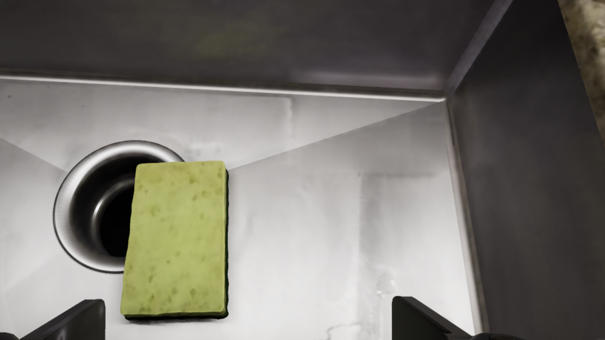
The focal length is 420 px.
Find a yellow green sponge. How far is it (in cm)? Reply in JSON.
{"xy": [195, 232], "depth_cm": 30.2}
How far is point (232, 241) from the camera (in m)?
0.319
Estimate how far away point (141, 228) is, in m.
0.304
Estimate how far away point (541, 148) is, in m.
0.234
